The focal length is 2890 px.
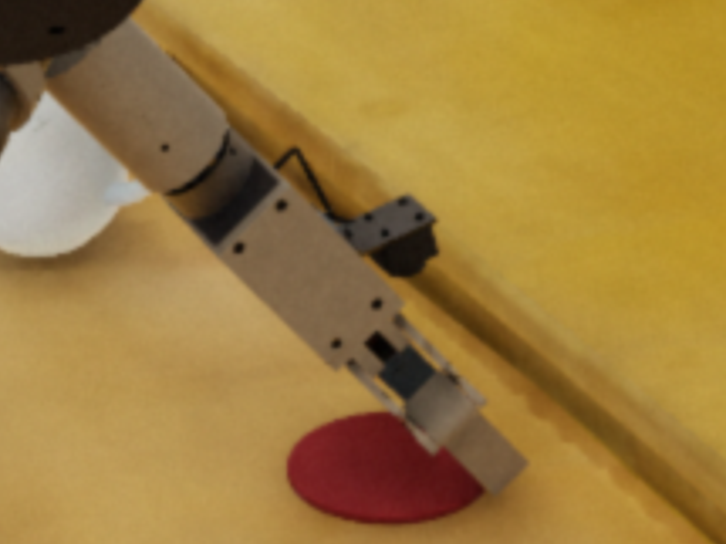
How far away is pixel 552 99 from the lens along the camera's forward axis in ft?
4.801

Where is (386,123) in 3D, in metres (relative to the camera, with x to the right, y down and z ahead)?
(0.011, -0.074, 1.441)

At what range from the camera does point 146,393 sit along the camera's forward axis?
131.4 centimetres

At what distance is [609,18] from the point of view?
1.558 m

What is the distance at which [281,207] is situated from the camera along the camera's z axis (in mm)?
1124

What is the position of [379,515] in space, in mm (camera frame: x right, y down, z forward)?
(7, 102, 1209)

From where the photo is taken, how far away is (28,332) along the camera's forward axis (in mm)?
1368

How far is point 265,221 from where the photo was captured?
3.684 feet

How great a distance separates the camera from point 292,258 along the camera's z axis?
113.5 cm

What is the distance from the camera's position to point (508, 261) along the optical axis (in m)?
1.303

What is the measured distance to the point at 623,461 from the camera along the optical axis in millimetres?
1257

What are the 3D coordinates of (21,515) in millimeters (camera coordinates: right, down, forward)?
(-145, 103, 1221)
